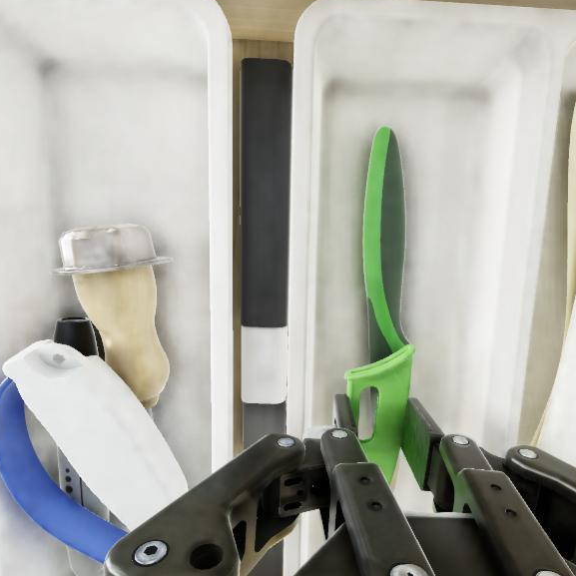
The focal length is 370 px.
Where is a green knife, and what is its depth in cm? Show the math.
Pixel: (383, 269)
Opposite edges: (363, 245), (406, 244)
Span in the image = sqrt((406 - 363)^2 + (245 - 244)^2) = 43 px
Actual span: about 2.0 cm
Distance from the camera = focal length * actual span / span in the image = 370 * 2.0 / 43 = 17.2 cm
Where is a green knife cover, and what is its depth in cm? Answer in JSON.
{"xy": [398, 376], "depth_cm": 15.8}
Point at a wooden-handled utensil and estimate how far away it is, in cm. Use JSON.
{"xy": [128, 285], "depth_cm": 15.7}
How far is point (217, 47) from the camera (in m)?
0.133
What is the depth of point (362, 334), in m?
0.195
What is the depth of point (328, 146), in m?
0.179
